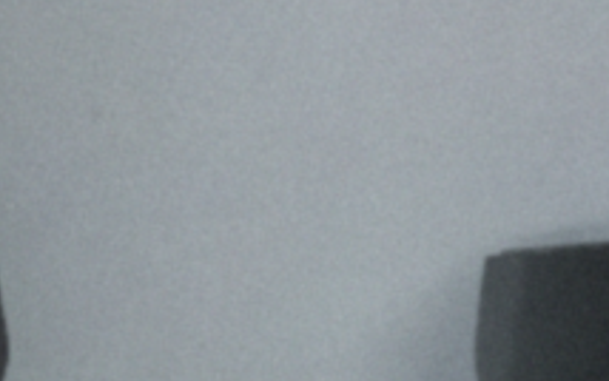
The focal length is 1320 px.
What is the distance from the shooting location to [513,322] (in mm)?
95

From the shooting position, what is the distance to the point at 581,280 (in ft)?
0.249

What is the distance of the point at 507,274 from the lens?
97 millimetres

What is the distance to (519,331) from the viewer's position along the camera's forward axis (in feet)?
0.305
